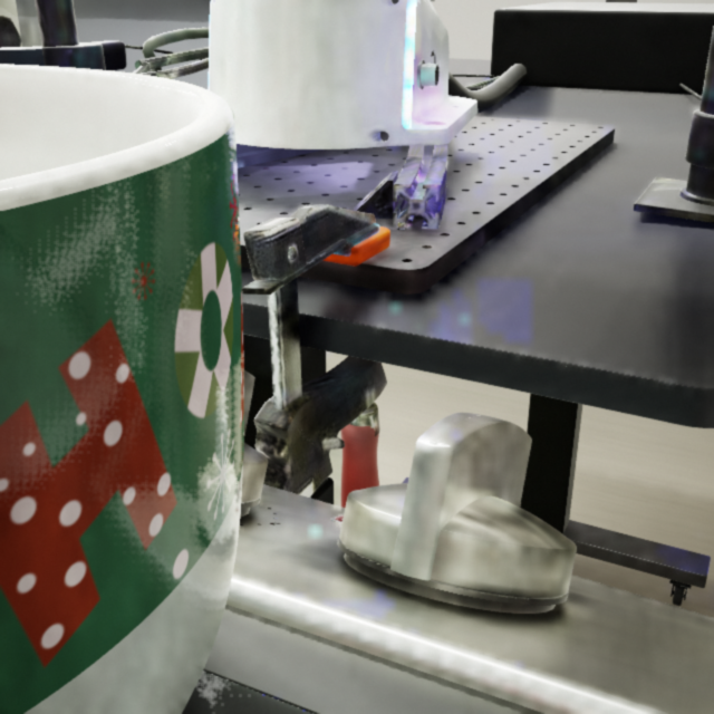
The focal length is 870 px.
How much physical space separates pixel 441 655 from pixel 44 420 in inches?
3.64

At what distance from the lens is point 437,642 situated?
142mm

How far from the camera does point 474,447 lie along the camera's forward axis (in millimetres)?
177

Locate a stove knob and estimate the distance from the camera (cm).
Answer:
(449, 520), 17.1 cm

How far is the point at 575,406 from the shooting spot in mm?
1482

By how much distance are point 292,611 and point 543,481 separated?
4.813 ft

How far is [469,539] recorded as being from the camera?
0.547 ft

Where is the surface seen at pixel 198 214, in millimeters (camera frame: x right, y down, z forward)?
(-15, -13, 82)

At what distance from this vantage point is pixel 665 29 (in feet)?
3.475

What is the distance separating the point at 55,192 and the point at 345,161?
23.68 inches

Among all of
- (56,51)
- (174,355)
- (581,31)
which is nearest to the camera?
(174,355)

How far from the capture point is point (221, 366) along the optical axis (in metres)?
0.093

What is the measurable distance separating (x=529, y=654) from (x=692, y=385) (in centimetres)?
21.4

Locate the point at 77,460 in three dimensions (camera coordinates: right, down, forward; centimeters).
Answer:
(-2.3, 0.8, 7.1)

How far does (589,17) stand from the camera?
1093 mm

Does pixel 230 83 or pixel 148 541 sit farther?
pixel 230 83

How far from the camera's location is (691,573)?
1504mm

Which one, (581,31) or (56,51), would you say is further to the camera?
(581,31)
